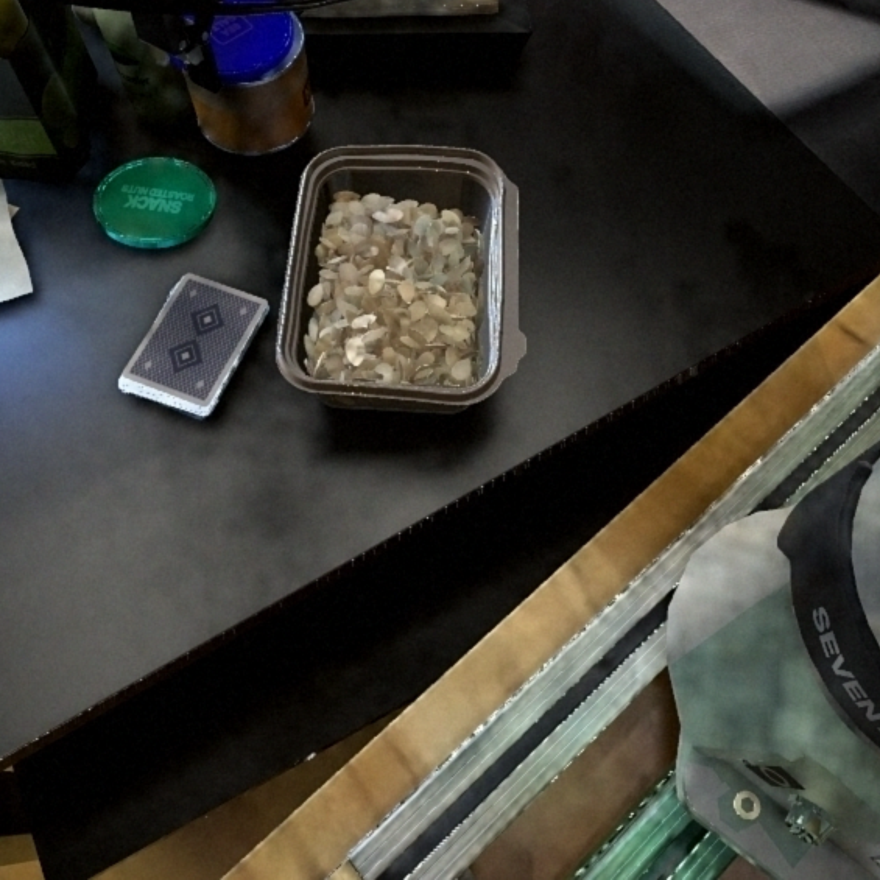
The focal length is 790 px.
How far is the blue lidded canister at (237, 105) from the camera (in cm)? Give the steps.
True span: about 8.8 cm
Edges: (199, 126), (308, 69)
Span in pixels = sqrt((308 - 199)^2 + (126 - 69)^2) = 123 px
Distance = focal length * true span / span in pixels = 790 * 8.8 / 123 = 56.5 cm
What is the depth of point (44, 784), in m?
0.70
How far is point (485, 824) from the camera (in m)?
0.35
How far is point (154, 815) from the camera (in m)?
0.69
